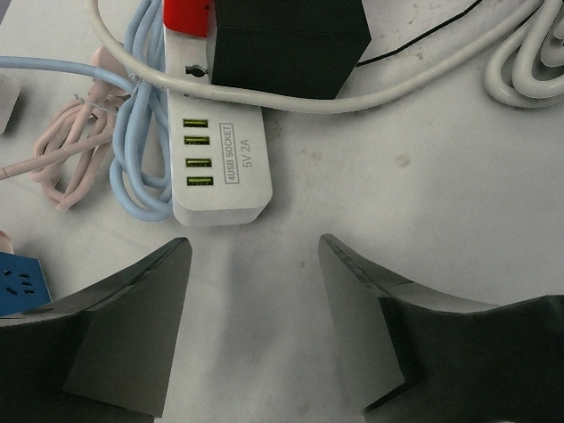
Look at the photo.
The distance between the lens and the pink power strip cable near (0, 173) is 0.17 meters.
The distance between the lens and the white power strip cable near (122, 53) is 0.15 meters.
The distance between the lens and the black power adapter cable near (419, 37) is 0.17 meters.
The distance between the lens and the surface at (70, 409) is 0.06 meters.
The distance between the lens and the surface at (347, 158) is 0.17 meters.
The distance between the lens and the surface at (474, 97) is 0.16 meters.
